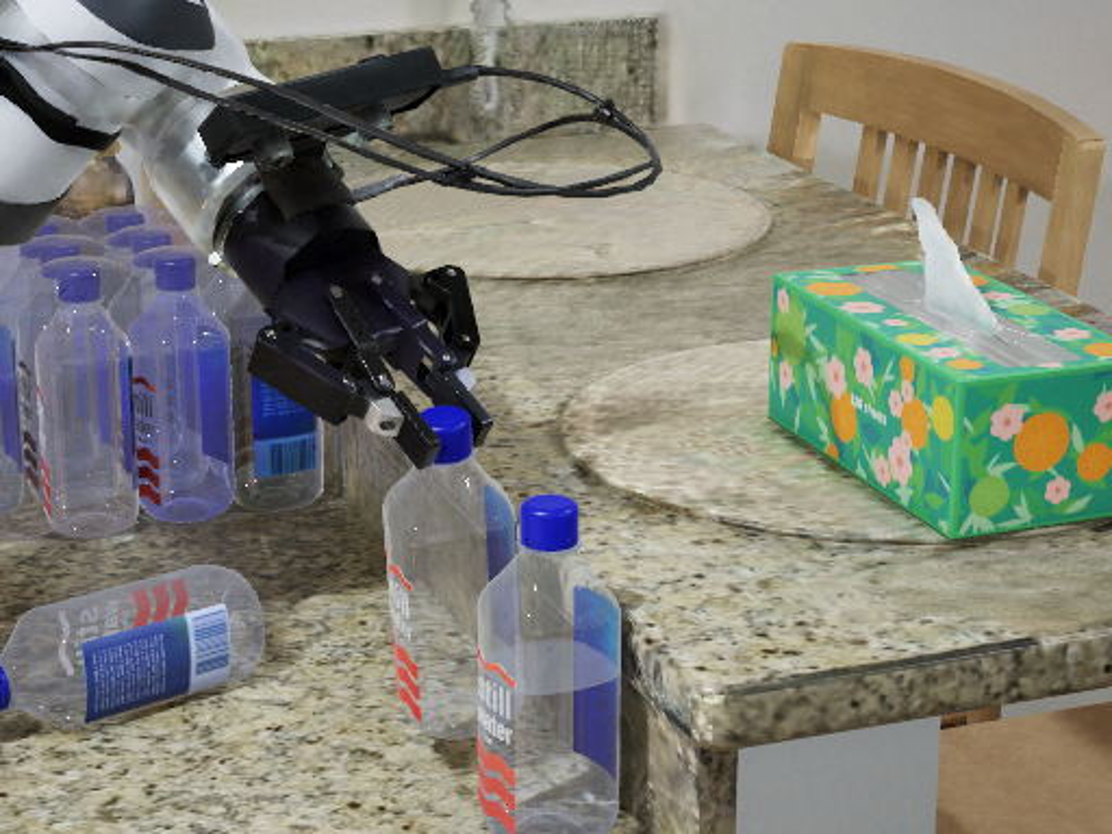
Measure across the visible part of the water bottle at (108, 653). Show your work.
Physical span ≈ 15.4 cm
Opposite edges: (9, 681), (262, 612)
Span in pixels = √((262 − 9)² + (681 − 612)²) = 262 px
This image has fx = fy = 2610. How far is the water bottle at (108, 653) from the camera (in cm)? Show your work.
Distance = focal length × physical span / span in pixels = 2610 × 15.4 / 262 = 153.4 cm
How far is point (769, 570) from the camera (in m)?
1.38
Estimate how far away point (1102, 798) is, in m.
1.90
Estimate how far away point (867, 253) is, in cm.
200.6
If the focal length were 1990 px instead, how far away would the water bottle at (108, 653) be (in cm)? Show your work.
Distance = focal length × physical span / span in pixels = 1990 × 15.4 / 262 = 117.0 cm
